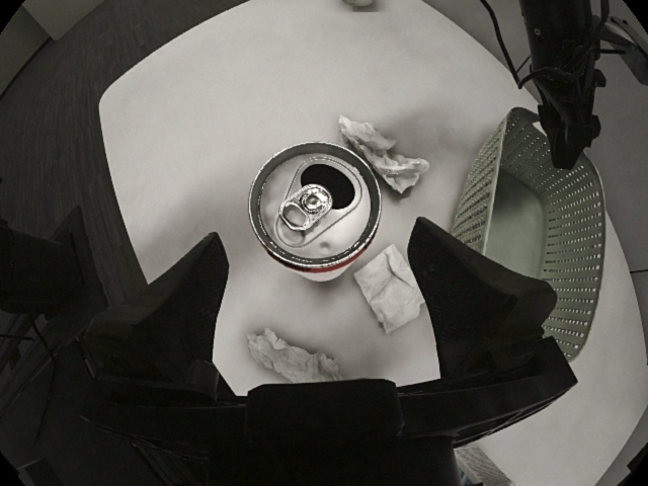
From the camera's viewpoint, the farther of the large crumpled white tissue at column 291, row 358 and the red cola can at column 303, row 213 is the large crumpled white tissue.
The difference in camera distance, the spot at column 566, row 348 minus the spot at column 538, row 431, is -2.0 in.
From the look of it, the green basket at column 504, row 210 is 9.9 in from the camera.
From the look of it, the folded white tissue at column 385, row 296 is 9.2 in from the camera.
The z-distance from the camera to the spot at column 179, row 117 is 11.0 in.
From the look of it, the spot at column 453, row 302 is 3.3 in from the camera.
